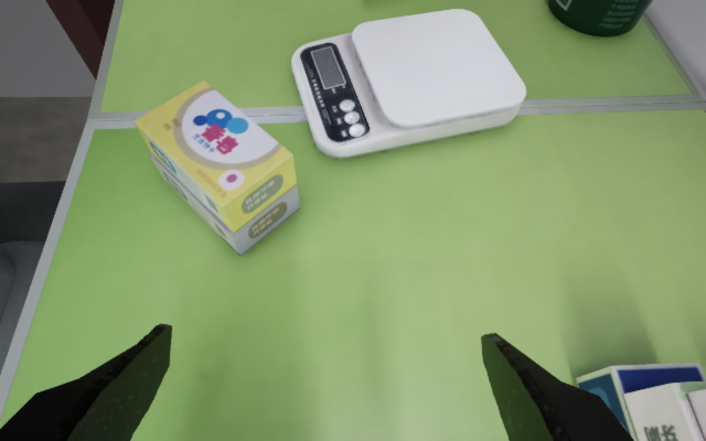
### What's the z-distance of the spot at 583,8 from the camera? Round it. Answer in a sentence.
The camera is 44cm from the spot at 583,8.

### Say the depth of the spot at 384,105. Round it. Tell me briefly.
Around 35cm.

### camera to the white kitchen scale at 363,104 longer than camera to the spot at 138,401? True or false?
true

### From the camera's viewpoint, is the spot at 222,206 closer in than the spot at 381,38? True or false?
true

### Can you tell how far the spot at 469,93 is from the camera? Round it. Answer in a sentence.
It's about 36cm away.

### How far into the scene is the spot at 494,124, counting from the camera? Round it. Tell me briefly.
38cm, roughly.

